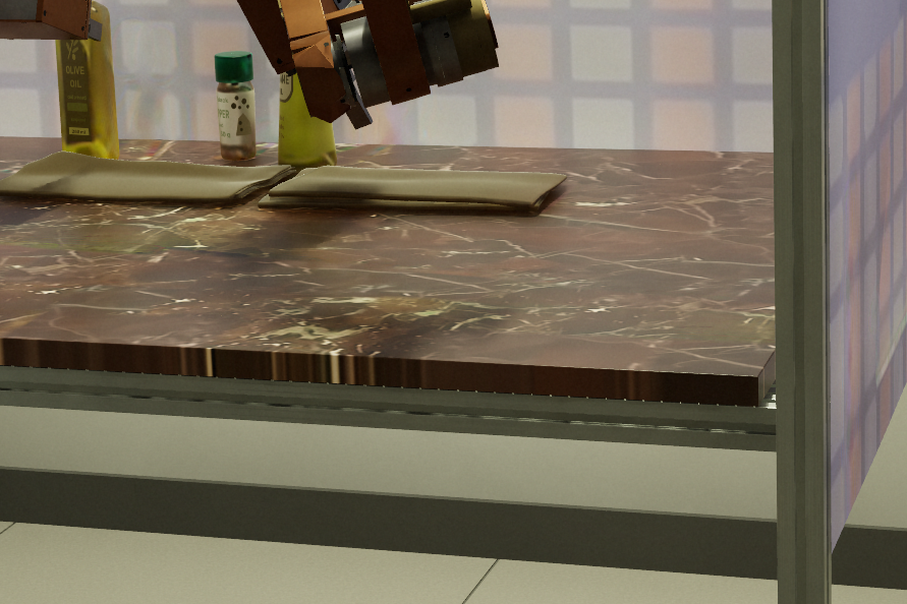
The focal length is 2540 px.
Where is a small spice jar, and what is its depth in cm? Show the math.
Location: (237, 146)
Opposite edges: (234, 83), (239, 160)
Apparent span = √((239 - 234)² + (160 - 83)²) = 77 px
Actual span ≈ 7.3 cm
Depth = focal length × actual span / apparent span = 2540 × 7.3 / 77 = 240.8 cm
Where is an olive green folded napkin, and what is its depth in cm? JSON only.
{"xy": [56, 169], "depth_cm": 233.0}
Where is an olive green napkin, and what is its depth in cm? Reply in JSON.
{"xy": [474, 206], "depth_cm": 211.7}
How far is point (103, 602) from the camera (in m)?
3.338
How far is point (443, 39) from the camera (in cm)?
180.0
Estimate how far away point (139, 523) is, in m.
3.598
